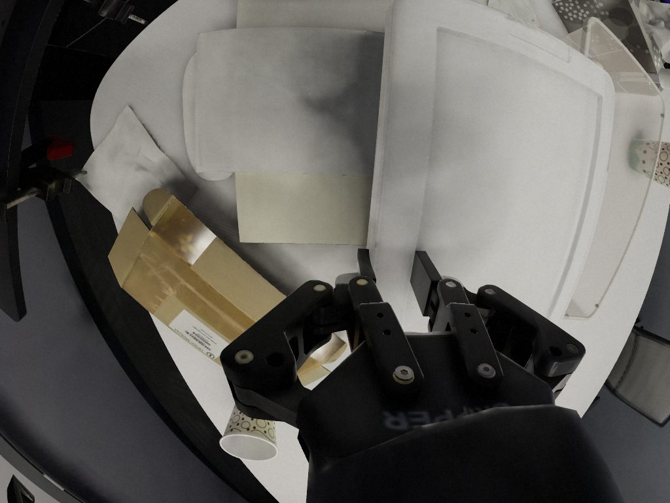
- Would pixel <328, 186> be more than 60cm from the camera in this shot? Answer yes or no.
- No.
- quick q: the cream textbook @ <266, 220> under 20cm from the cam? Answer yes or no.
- No.
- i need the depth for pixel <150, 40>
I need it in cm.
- 22.5cm.
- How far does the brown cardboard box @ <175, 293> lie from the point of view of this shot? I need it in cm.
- 29.4cm.
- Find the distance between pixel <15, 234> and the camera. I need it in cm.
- 18.3cm.
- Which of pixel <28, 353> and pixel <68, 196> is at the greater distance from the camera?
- Pixel <68, 196>.
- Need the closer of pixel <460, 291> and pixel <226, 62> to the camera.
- Pixel <460, 291>.
